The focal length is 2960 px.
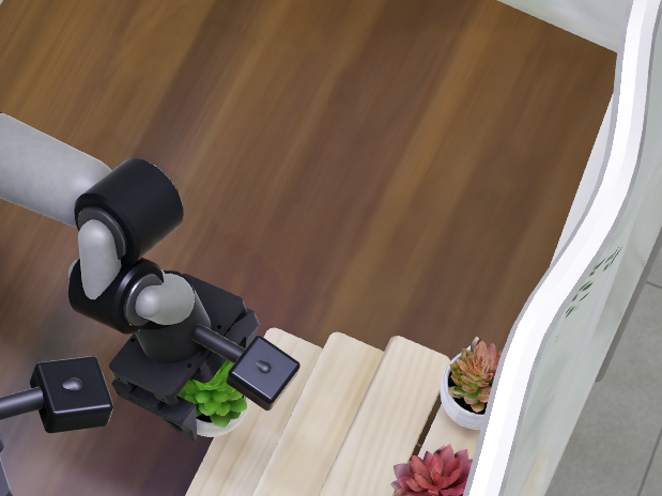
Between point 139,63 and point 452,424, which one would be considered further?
point 139,63

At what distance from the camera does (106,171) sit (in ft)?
7.238

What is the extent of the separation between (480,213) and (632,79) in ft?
3.752

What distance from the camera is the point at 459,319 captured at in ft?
8.377

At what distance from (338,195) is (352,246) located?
51 mm

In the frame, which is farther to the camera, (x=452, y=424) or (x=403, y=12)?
(x=403, y=12)

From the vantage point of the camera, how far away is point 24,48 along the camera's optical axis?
2.628 metres

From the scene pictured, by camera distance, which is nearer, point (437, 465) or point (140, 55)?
point (437, 465)

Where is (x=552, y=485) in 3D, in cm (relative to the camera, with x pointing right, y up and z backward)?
(24.6, -26.5, -328.9)

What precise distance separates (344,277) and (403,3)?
0.914 feet

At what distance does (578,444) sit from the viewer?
3312mm

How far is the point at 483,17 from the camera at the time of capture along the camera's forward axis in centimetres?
267.9

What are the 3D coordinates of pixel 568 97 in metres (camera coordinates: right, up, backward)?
(0.213, 0.135, -2.652)

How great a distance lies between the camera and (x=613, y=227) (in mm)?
1425

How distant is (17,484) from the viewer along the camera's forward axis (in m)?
2.458

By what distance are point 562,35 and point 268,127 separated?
0.285 metres

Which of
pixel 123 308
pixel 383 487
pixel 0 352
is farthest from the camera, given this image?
pixel 0 352

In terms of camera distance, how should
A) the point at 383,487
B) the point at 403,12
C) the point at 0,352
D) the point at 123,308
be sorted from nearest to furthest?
the point at 123,308
the point at 383,487
the point at 0,352
the point at 403,12

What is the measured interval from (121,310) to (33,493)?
32.5 centimetres

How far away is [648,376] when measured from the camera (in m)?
3.353

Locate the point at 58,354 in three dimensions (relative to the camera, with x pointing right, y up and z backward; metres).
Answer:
(-0.231, -0.090, -2.509)

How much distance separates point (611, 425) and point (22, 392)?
1.588 metres

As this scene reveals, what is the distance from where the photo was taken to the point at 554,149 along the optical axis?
8.627 feet
